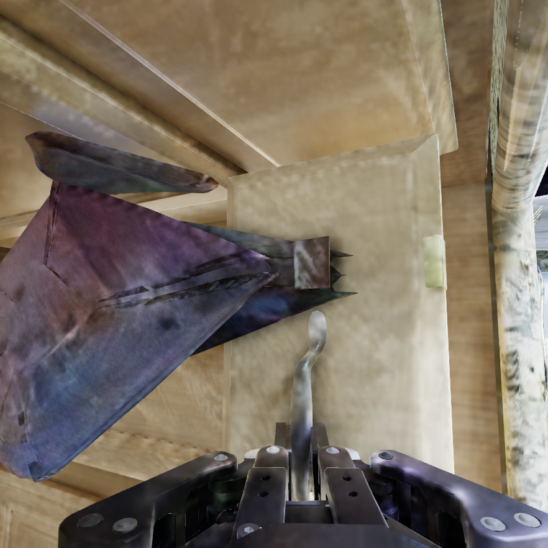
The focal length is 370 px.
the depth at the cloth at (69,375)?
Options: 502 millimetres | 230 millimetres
230 millimetres
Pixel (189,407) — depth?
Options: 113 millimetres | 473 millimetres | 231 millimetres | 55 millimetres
473 millimetres
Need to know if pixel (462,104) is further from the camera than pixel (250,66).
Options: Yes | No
Yes
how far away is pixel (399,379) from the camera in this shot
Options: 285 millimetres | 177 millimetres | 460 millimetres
177 millimetres
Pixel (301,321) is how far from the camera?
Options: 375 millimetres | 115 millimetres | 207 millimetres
207 millimetres
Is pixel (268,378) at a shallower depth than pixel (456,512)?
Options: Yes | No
No
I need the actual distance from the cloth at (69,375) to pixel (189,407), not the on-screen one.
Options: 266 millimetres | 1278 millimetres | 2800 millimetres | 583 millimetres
266 millimetres
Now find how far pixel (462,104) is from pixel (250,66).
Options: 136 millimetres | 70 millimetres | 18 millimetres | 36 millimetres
136 millimetres
